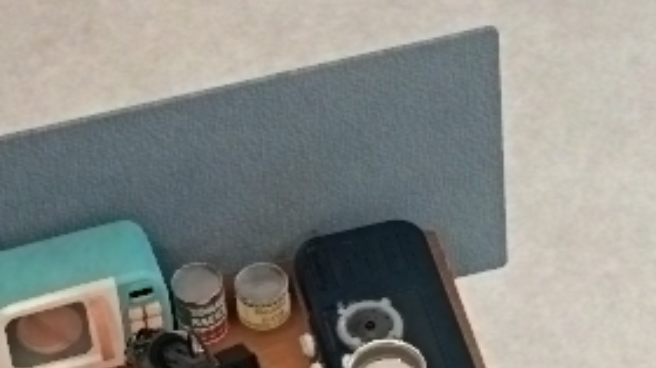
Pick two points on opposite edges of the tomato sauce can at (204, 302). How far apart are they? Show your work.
Real size ≈ 6.1 cm
Opposite edges: (175, 307), (224, 300)
Size in the image = √((224 − 175)² + (307 − 300)²) = 49 px
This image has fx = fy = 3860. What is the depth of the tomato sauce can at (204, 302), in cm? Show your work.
Distance = focal length × real size / size in the image = 3860 × 6.1 / 49 = 480.5 cm
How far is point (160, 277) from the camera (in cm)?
472.3
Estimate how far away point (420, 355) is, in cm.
470.8
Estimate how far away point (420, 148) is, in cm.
484.6
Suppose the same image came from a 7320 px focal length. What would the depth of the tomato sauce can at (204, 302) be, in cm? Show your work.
Distance = focal length × real size / size in the image = 7320 × 6.1 / 49 = 911.3 cm
